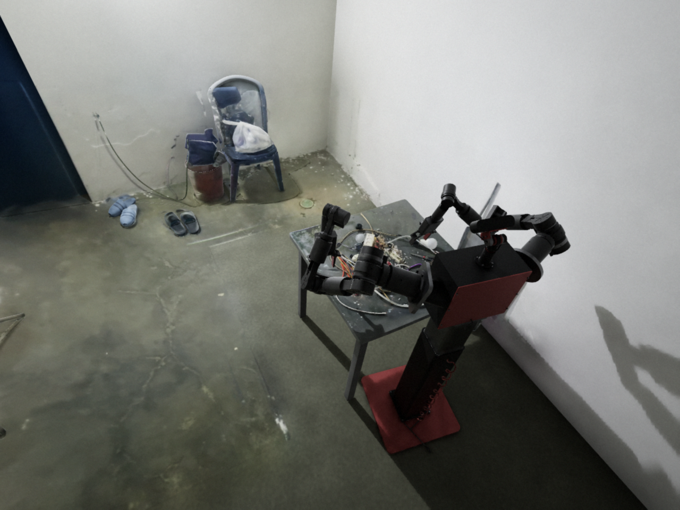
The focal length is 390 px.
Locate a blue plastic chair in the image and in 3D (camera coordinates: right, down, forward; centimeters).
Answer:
(270, 154), at (-60.3, -86.9, 333.3)

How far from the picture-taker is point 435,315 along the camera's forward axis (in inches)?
59.77

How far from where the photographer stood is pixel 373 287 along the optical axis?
4.488ft

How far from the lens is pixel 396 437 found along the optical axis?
2202 millimetres

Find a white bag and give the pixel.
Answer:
(241,139)

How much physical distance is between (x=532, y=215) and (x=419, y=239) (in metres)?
0.642

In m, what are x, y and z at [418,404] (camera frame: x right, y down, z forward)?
(0.442, 0.834, 2.161)

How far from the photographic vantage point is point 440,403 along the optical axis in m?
2.361

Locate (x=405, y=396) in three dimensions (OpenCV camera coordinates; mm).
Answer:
(369, 797, 2172)

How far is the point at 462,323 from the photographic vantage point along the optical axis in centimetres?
155.5

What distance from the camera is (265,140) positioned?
10.806ft

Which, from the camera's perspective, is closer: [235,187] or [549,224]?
[549,224]

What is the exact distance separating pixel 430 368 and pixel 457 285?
0.661 metres

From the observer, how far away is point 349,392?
226.5 cm

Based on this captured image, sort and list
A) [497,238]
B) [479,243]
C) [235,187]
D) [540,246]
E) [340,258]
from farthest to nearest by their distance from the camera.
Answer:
[235,187] → [479,243] → [340,258] → [540,246] → [497,238]

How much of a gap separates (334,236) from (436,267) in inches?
18.79

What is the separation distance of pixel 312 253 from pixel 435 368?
2.708ft

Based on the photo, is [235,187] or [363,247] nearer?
[363,247]

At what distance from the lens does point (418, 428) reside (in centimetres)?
224.7
